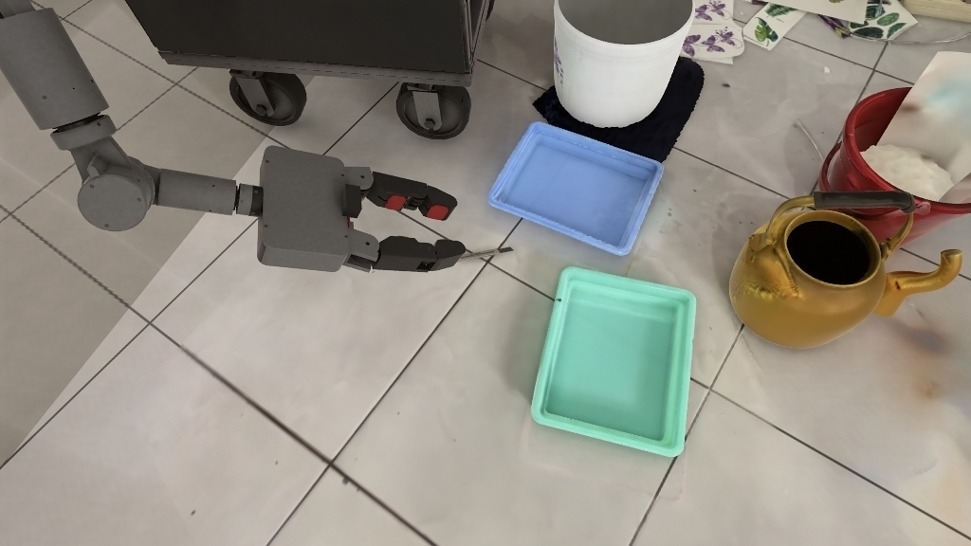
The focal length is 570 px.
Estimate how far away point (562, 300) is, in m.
0.928
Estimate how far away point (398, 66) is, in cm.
88.4
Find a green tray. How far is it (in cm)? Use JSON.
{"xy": [620, 345], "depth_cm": 91.6}
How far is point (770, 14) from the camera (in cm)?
128.7
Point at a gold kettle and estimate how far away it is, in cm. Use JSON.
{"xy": [817, 294], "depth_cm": 79.5}
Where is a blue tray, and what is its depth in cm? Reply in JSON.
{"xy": [588, 198], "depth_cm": 105.9}
